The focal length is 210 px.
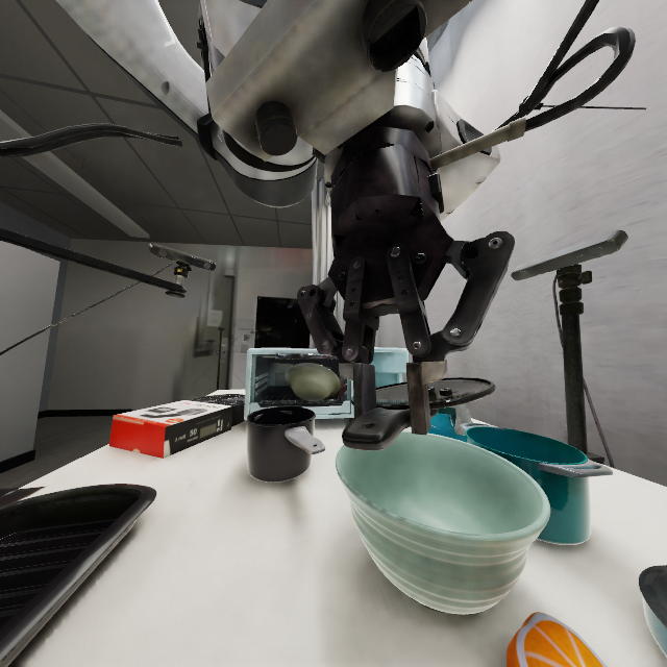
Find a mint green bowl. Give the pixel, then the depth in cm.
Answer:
(487, 518), 20.0 cm

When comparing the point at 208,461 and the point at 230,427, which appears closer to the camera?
the point at 208,461

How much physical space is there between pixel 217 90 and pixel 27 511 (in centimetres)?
42.7

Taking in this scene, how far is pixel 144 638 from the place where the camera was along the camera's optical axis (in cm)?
14.0

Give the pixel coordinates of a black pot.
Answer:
(283, 431)

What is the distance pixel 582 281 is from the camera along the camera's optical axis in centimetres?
42.6

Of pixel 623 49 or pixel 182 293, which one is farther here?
pixel 182 293

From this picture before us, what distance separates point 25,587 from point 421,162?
1.423 ft

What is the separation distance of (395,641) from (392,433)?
0.558 feet

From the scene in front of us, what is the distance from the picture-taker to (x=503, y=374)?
0.764m

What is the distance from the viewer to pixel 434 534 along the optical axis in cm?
12.1

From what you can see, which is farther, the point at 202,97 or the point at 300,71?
the point at 202,97

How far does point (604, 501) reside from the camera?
0.275 meters

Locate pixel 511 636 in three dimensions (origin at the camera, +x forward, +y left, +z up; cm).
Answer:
(14.2, -12.0, -20.5)

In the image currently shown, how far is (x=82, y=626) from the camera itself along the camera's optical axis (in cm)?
14.6

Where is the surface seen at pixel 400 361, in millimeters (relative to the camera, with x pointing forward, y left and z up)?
(573, -183, -75)

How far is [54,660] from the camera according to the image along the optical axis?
130 millimetres

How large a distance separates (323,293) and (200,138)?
229 millimetres

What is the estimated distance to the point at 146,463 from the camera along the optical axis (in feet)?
1.191
